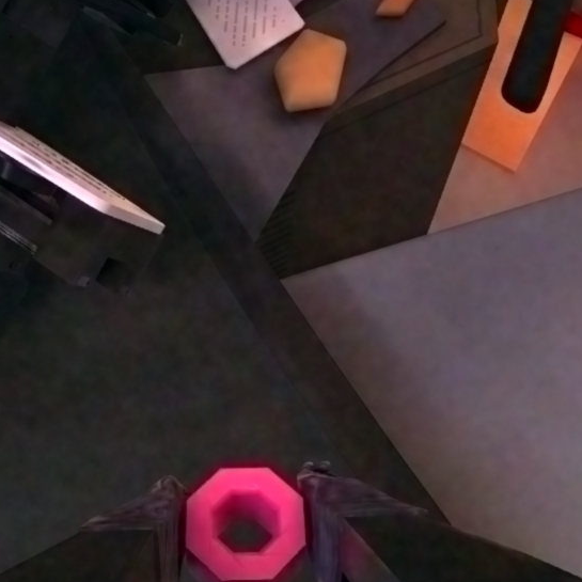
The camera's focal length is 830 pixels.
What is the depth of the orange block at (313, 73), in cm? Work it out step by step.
Real size ≈ 4.3 cm
Edge pixels: (275, 65), (340, 79)
Size in pixels = √((340 − 275)² + (79 − 65)²) = 66 px
Distance from the camera = focal length × real size ÷ size in pixels = 830 × 4.3 ÷ 66 = 54.1 cm
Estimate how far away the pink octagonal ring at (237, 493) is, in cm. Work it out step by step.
Real size ≈ 2.0 cm
Edge pixels: (186, 536), (306, 536)
Size in pixels = 306 − 186 = 120 px
Distance from the camera = focal length × real size ÷ size in pixels = 830 × 2.0 ÷ 120 = 13.8 cm
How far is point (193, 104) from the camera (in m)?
0.541
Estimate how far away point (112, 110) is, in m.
0.364
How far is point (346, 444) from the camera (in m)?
0.299
